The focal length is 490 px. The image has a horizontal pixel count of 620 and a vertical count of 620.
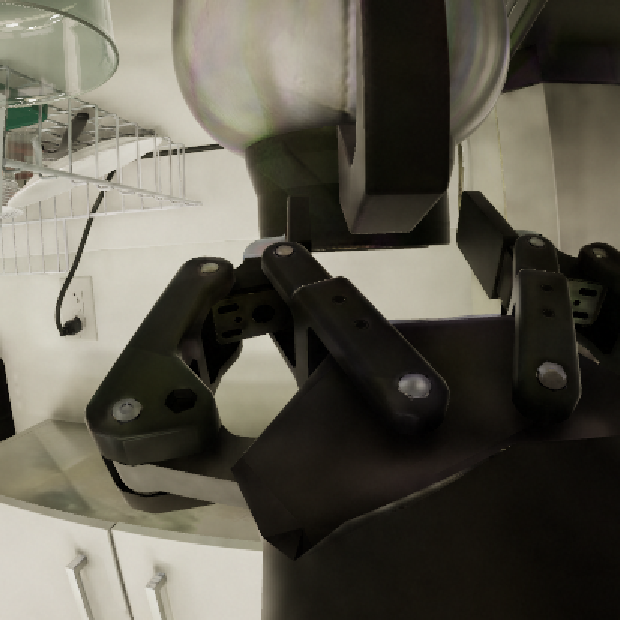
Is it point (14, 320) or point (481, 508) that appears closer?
point (481, 508)

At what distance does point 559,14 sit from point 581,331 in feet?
0.877

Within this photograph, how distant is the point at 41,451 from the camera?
2.267ft

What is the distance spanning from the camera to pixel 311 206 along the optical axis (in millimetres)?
184

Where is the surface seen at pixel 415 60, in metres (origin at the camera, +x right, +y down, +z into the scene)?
(0.026, -0.059, 0.104)

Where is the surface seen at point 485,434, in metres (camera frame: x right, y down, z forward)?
(0.029, 0.021, 0.076)

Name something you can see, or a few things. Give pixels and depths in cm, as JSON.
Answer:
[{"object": "coffee carafe", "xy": [337, 15], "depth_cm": 13.8}]

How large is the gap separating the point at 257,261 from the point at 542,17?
297 millimetres

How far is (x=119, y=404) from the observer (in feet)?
0.260

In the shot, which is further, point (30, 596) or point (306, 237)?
point (30, 596)

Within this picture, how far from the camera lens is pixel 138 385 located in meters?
0.084

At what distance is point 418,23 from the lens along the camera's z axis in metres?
0.101

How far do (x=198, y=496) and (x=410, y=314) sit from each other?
658 millimetres

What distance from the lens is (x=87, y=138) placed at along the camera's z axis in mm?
585

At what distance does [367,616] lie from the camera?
0.040 metres

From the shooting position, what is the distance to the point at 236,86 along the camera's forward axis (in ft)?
0.539

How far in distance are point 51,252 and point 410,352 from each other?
0.860 meters
